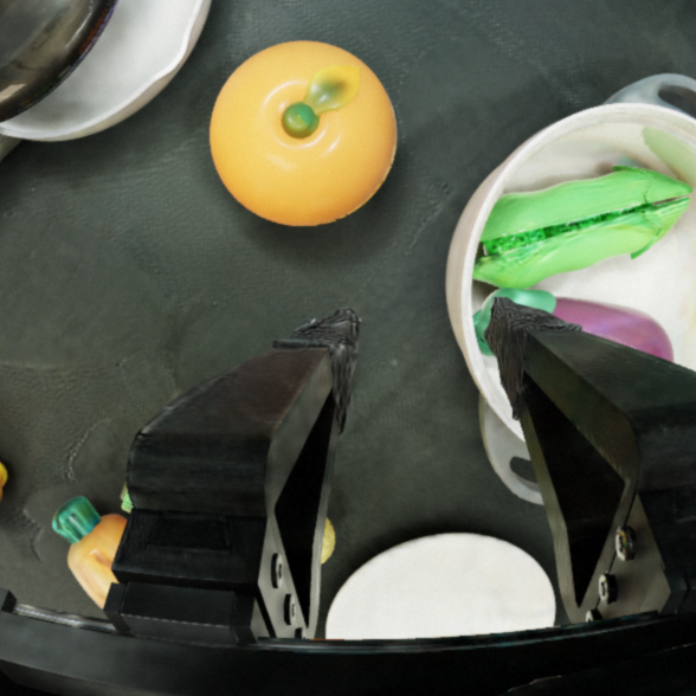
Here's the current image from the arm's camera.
camera to point (317, 142) distance pls
(Unit: cm) 15.9
Given 10 centimetres, is the toy orange @ (327, 155) nearer the camera than that? nope
Need the closer of the toy pea pod @ (545, 201) and point (523, 595) to the camera. toy pea pod @ (545, 201)
How far off is point (148, 142) from whoever took this picture, in cm? 20.7
Check whether the distance from the camera to point (30, 227) exceeds 50 centimetres. nope
Would point (240, 111) be farther from the viewpoint than point (478, 97)? nope
Distance of the toy pea pod @ (545, 201) relative to point (478, 97), in cm? 5.0
